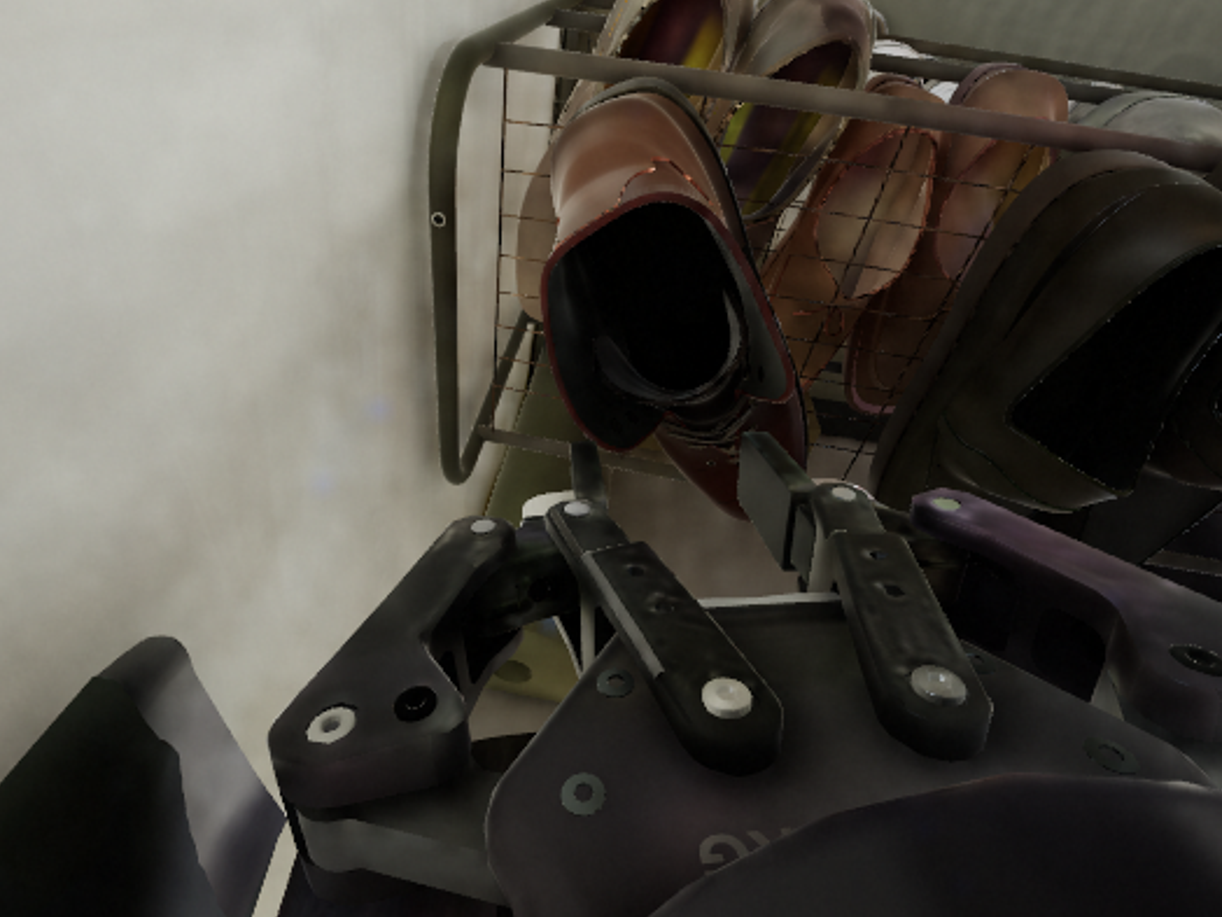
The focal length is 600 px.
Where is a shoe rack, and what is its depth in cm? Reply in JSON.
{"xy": [1055, 134], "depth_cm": 31.0}
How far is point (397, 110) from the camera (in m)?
0.263
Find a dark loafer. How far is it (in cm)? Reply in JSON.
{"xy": [1069, 318], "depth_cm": 28.8}
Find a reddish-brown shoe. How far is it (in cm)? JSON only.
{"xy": [668, 369], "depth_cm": 38.4}
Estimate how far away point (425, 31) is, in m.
0.279
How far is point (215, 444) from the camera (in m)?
0.177
